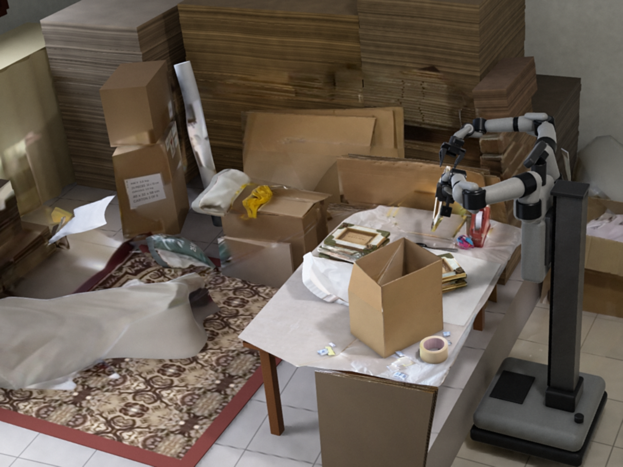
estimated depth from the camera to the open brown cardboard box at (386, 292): 3.6 m
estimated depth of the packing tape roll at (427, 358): 3.7 m
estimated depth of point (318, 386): 3.8 m
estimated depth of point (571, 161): 5.9 m
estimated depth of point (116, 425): 4.3 m
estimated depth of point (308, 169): 5.4 m
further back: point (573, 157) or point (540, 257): point (573, 157)
